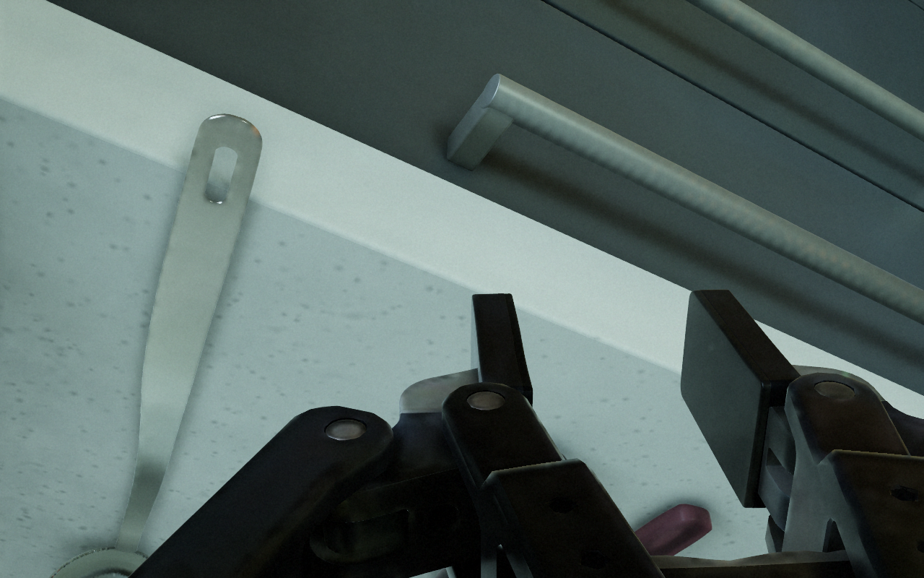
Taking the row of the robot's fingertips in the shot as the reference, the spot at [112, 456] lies below it.
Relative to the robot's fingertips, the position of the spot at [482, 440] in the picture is lower.
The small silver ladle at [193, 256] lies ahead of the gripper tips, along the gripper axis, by 97 mm.
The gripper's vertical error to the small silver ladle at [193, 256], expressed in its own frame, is 18 mm down.
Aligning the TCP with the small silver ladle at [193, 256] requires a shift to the left.
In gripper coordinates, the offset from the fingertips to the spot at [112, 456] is 149 mm left, 119 mm down and 157 mm forward.
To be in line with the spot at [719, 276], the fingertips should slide 90 mm right.
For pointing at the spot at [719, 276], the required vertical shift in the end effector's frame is down.
